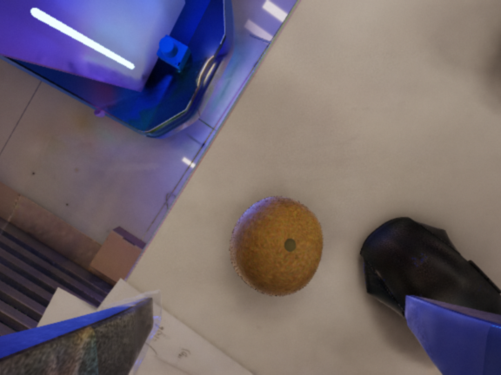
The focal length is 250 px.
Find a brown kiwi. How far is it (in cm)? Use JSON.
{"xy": [283, 247], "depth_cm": 12.1}
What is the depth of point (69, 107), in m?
0.90
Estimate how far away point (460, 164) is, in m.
0.18
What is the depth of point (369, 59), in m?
0.17
